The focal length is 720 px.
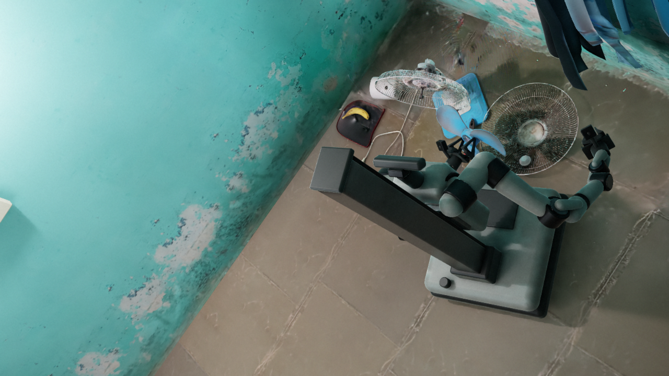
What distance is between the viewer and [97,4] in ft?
8.777

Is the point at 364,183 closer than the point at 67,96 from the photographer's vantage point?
Yes

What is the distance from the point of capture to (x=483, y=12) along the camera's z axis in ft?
10.857

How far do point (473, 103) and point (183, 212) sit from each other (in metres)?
1.445

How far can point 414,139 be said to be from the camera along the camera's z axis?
3.386m

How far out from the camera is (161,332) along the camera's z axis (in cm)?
371.8

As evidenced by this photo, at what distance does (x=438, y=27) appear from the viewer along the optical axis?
353.2 centimetres

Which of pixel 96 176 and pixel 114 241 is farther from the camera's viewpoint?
pixel 114 241

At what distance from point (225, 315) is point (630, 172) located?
2067 mm

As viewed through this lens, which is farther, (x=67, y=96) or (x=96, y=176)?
(x=96, y=176)

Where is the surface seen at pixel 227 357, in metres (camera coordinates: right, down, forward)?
(-0.535, 0.848, 3.589)

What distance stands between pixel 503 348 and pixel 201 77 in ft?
5.532

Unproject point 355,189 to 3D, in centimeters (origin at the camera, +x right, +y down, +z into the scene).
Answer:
(5.8, 0.4, 199.9)

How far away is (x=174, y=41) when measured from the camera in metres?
2.945

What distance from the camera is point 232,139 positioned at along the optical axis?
3.379 meters

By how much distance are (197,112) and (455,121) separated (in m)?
1.130

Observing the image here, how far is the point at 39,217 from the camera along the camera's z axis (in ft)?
9.716
